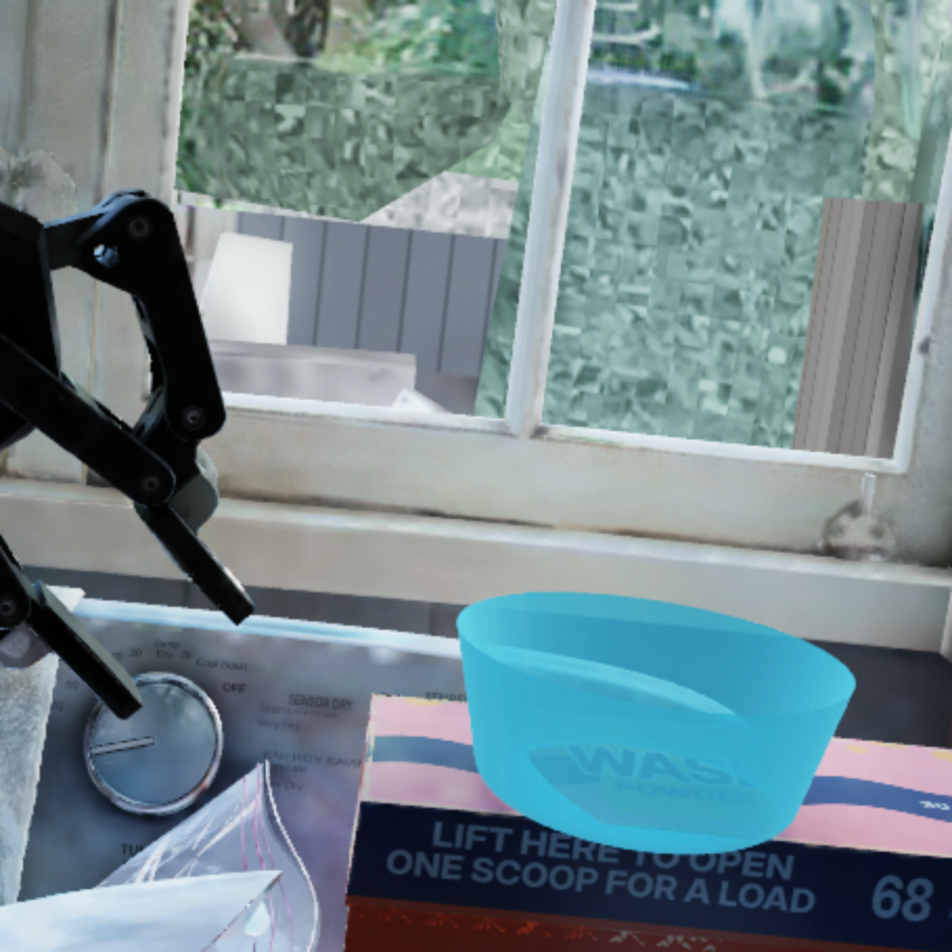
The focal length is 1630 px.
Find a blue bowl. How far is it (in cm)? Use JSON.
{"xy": [683, 695], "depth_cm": 54.0}
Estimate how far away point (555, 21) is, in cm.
102.2
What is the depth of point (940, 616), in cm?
104.7
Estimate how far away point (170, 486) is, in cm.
39.2
